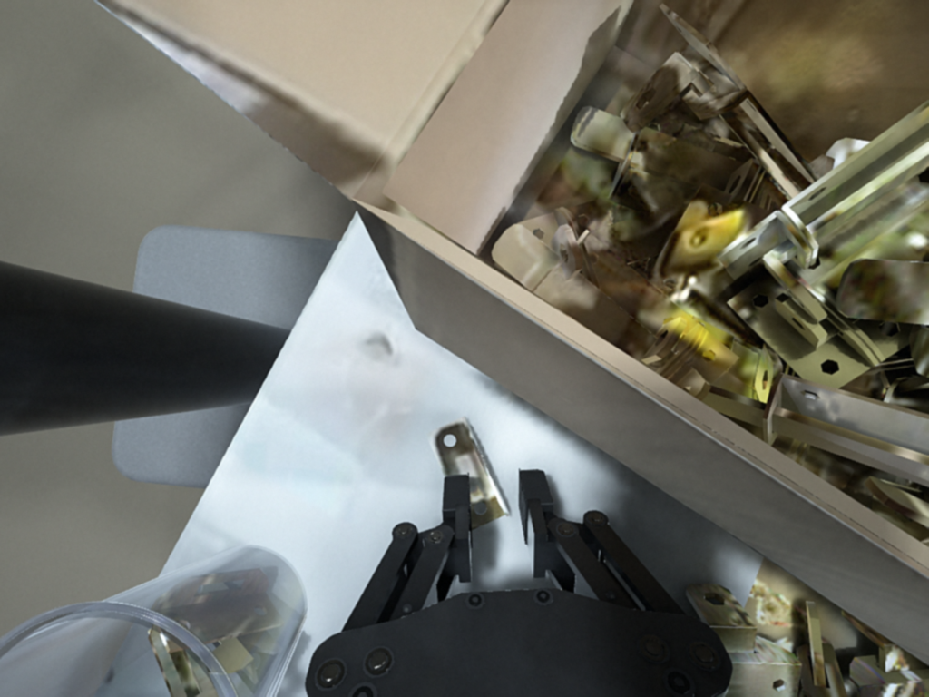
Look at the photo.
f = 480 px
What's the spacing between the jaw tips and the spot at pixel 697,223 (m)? Roughly 0.11 meters
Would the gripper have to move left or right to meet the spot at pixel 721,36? Right
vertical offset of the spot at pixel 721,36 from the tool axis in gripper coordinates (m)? Up 0.14 meters
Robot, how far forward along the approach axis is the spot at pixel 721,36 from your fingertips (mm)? Roughly 49 millimeters
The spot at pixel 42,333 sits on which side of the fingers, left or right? Left
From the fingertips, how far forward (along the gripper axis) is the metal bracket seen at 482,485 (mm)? Roughly 7 millimeters
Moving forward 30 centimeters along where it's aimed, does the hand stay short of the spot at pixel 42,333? No
